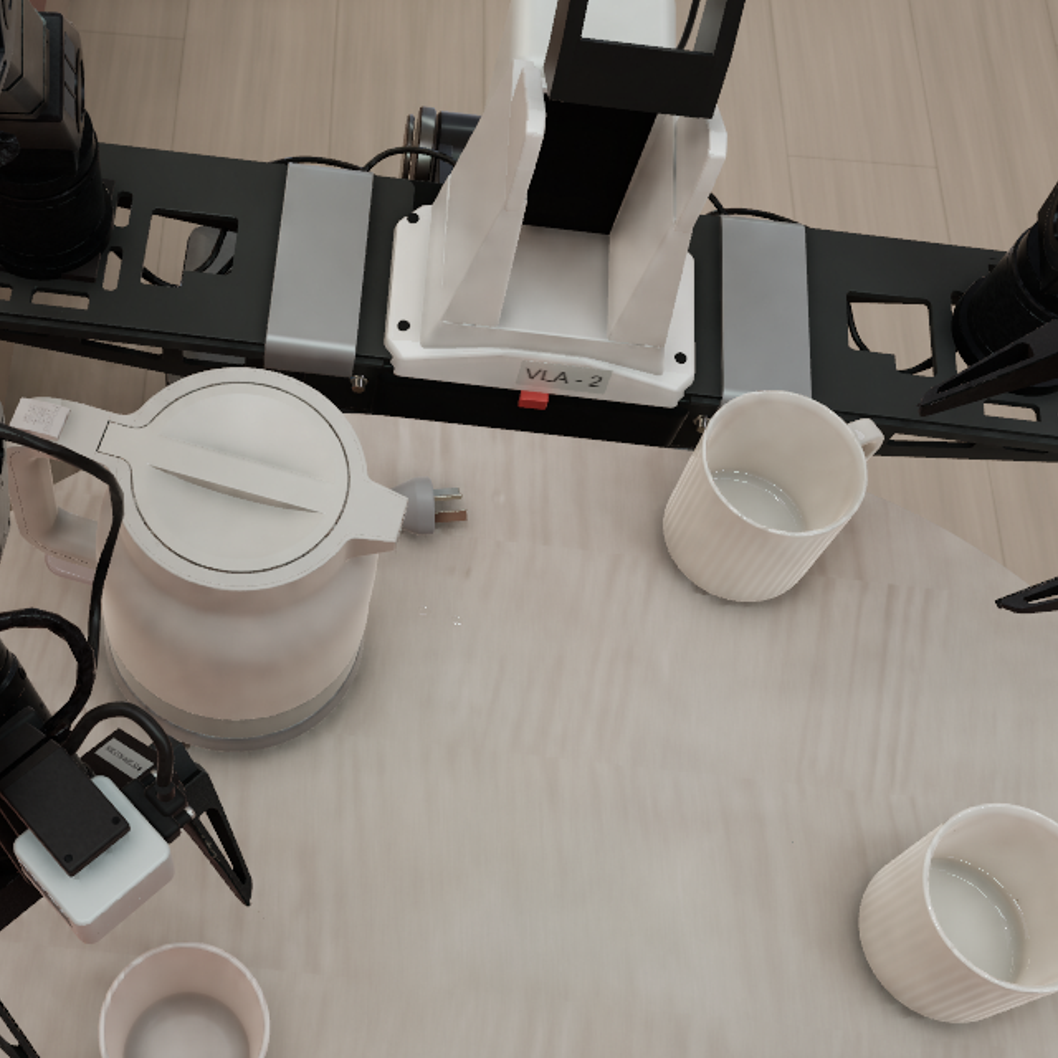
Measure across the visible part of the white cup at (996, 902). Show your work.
Real size ≈ 12.1 cm
Edges: (921, 1014), (1053, 820)
Size in pixels = √((1053 − 921)² + (1014 − 820)²) = 235 px
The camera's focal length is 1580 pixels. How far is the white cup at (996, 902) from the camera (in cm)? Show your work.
Depth = focal length × real size / size in pixels = 1580 × 12.1 / 235 = 81.4 cm
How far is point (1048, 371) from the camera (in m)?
0.738
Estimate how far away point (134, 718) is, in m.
0.552
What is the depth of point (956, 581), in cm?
93.6
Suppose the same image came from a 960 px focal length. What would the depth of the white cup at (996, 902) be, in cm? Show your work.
Depth = focal length × real size / size in pixels = 960 × 12.1 / 235 = 49.4 cm
